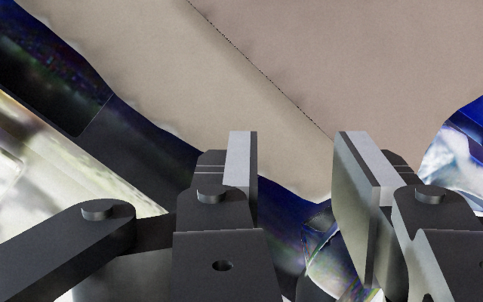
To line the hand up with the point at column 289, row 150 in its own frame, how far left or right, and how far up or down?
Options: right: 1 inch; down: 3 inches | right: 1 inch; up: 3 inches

right: 1 inch; down: 3 inches

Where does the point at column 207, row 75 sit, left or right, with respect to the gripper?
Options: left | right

left

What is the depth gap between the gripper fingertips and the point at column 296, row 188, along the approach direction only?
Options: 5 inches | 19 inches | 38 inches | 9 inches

9 inches

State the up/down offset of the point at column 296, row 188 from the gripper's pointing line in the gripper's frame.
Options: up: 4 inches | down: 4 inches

down: 4 inches

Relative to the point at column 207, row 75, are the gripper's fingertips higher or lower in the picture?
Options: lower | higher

lower

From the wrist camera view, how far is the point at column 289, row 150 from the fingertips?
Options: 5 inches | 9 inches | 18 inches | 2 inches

9 inches

